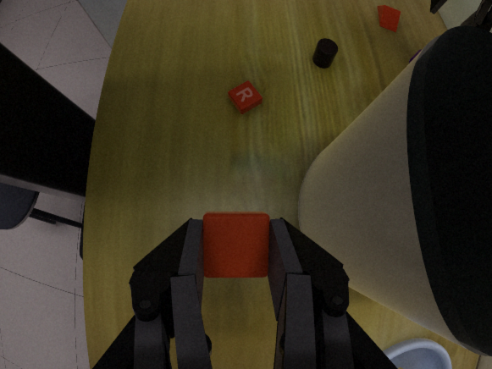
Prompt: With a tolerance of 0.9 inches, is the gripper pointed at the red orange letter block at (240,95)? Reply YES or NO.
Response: NO

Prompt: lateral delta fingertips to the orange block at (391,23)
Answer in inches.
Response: 10.5 inches to the right

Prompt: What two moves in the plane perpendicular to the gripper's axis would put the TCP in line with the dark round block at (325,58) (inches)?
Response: 4.8 inches to the right and 4.2 inches up

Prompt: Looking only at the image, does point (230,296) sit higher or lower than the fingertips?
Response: lower

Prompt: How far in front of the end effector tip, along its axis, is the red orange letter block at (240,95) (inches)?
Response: 8.6 inches

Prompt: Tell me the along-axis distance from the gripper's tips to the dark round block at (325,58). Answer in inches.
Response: 9.1 inches

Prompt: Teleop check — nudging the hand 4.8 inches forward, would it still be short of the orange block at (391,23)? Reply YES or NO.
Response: YES

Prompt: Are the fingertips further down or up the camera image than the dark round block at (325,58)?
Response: down

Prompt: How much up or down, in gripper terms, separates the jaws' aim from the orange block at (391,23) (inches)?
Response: 7.6 inches up

